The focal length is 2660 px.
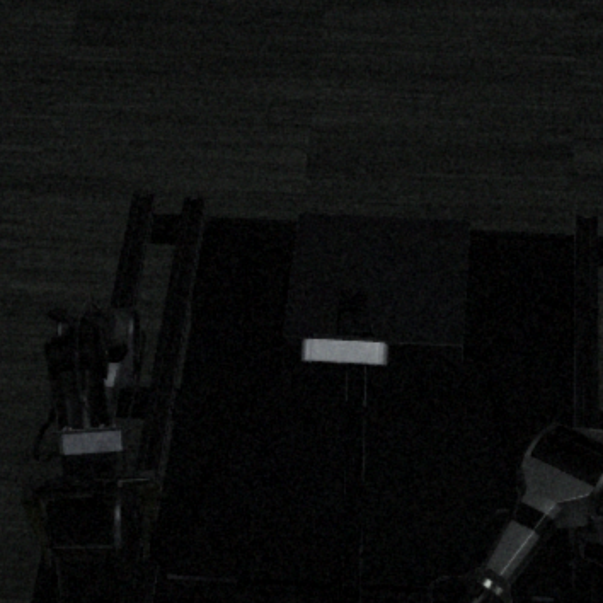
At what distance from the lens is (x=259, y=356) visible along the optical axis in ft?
11.403

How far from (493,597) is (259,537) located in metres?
0.650

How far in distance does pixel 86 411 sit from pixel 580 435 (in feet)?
1.783

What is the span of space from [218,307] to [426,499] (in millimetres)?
452

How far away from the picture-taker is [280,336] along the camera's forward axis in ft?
11.506

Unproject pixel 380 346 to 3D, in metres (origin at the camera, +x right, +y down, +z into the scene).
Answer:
(0.083, 0.047, 2.787)

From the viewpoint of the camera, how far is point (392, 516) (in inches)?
127.89

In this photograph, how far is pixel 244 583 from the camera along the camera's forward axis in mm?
3170

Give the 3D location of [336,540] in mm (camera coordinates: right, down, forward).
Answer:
(40, 273, 3038)

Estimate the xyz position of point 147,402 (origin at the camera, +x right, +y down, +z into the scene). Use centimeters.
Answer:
(-19.5, 12.8, 337.1)

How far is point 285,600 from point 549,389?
50.1 cm

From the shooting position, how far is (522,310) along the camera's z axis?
11.640 feet

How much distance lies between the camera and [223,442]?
10.960 feet

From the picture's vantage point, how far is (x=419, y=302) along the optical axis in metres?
3.453

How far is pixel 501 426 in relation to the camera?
11.047 ft

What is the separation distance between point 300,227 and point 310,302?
15.7 cm

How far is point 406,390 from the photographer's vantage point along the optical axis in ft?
11.238
